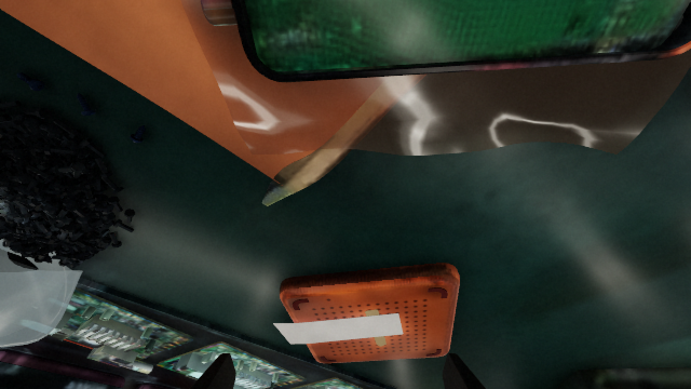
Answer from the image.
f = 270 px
(1) I'm wondering how far the spot at [554, 260] is from the perforated cover at [387, 295].
Solution: 114 millimetres
(2) Where along the depth axis is the circuit board at [121, 327], counting from the camera?
Solution: 228 millimetres
(3) Tell me the distance between the camera and the perforated cover at [387, 295].
Solution: 186 millimetres
(4) How far off is the spot at [120, 319] from whoever took this picture?
Solution: 223 millimetres
(5) The spot at [82, 260] is how far from the camera?
Solution: 179 millimetres
(6) Give me the range from the camera to the spot at [56, 199].
Solution: 143 millimetres
(7) What's the straight distance from the spot at [120, 319] over to the circuit board at [121, 327]?
Solution: 11 millimetres
(8) I want to know how far the spot at [218, 260] is from the camera.
Solution: 185 millimetres
